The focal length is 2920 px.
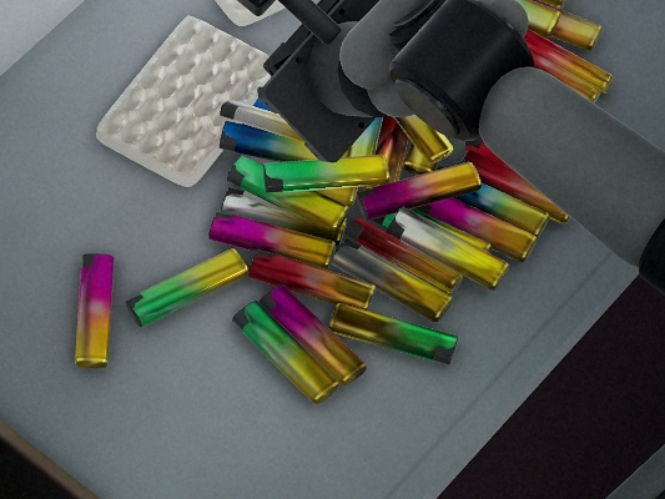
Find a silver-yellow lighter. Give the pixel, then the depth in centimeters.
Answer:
(245, 206), 189.9 centimeters

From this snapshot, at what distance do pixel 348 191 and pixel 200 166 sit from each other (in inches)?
3.88

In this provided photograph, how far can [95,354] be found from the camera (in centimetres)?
183.1

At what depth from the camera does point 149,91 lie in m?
1.944

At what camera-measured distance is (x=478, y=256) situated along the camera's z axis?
1877 mm

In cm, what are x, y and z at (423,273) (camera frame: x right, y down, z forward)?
(5.8, 1.6, 187.4)

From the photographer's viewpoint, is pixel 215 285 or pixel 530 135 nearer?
pixel 530 135

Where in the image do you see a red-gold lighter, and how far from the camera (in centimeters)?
(321, 287), 186.9 centimeters

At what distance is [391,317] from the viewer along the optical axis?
1862 millimetres

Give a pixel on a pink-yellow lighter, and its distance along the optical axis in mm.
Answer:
(333, 361), 1839 mm

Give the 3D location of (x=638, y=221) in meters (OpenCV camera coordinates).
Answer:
(0.163, -0.015, 1.564)

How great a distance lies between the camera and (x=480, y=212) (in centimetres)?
190.8

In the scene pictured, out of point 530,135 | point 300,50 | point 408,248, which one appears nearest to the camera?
point 530,135

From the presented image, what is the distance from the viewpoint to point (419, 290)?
187.2 centimetres

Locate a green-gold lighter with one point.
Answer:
(429, 341)

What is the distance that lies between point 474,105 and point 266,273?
1.017 feet

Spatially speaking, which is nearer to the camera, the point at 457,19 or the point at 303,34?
the point at 457,19

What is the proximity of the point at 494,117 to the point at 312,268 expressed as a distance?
0.308 m

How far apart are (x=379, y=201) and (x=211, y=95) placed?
0.143 metres

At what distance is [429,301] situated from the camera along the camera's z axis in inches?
73.54

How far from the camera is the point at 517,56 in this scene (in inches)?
63.38
